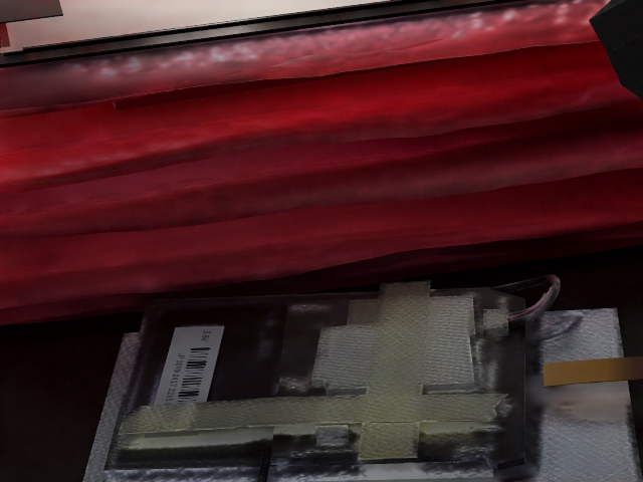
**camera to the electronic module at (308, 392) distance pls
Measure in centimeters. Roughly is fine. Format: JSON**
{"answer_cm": 64}

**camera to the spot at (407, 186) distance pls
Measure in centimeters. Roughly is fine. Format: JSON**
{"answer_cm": 71}

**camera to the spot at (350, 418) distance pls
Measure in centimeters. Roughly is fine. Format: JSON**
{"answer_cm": 62}

